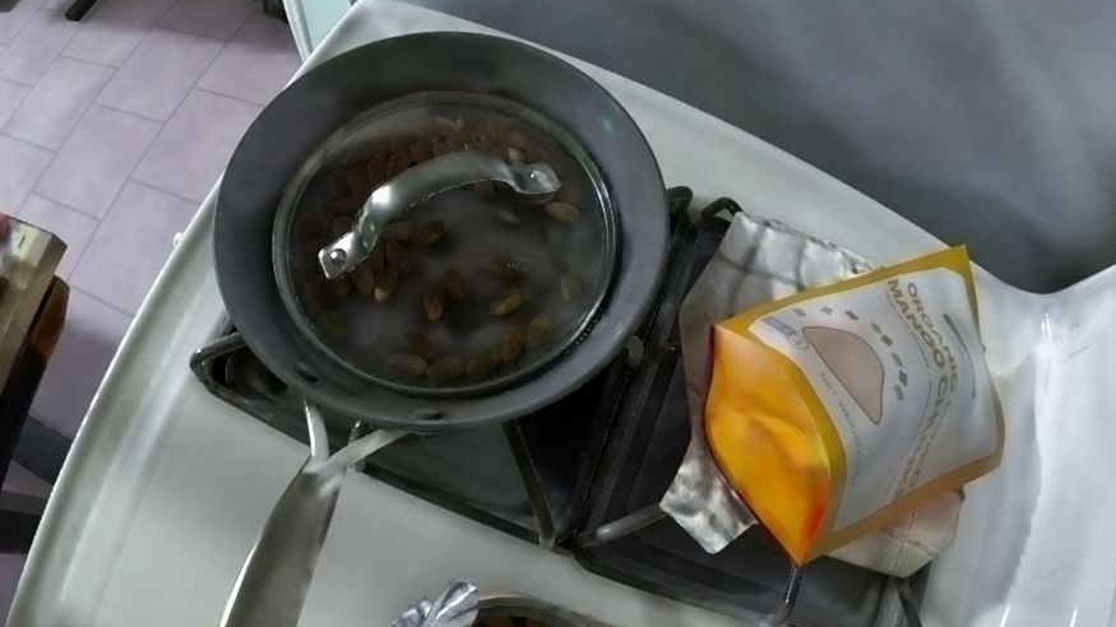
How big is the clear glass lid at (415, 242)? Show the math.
Actual span ≈ 16.8 cm
Opposite edges: (272, 242), (616, 242)
Span in pixels = 616 - 272 = 344 px
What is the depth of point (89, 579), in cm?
27.8
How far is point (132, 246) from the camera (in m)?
1.262
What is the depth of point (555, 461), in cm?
34.2
